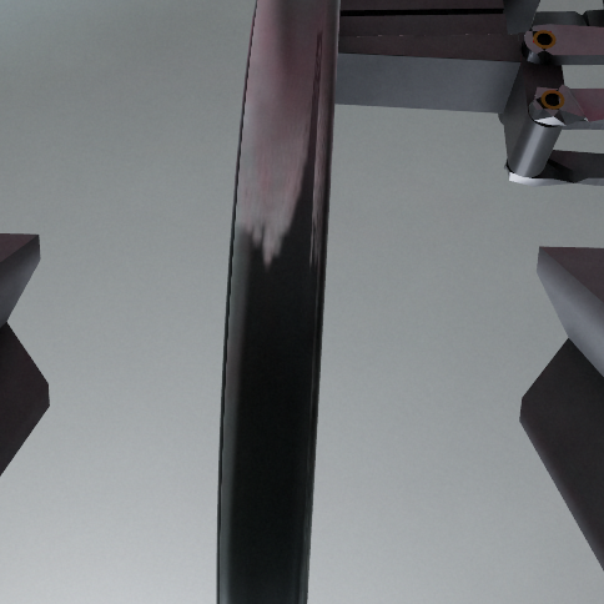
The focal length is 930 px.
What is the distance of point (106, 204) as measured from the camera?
53.83 inches

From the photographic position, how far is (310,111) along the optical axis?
5.91 inches

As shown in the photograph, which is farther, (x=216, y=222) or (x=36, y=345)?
(x=36, y=345)

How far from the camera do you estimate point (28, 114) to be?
1.38 metres

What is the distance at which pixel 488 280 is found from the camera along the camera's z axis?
4.039 ft

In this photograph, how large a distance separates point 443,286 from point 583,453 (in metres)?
1.17

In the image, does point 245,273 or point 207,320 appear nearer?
point 245,273

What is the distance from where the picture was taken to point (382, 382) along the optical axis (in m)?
1.30

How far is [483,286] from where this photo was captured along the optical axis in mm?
1234

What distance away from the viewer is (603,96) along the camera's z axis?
0.806 feet

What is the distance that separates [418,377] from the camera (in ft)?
4.21

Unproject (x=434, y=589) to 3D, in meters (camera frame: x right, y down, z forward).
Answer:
(0.194, 0.419, 1.339)

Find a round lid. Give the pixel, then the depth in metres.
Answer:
(268, 272), 0.142 metres

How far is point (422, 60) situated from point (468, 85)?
17 mm

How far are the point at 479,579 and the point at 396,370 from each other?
327 mm

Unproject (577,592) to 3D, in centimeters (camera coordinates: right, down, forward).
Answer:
(38.1, 40.2, 127.9)

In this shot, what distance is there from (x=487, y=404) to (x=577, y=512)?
1204 millimetres

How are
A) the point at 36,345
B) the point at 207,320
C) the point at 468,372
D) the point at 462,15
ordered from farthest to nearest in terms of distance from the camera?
the point at 36,345, the point at 207,320, the point at 468,372, the point at 462,15
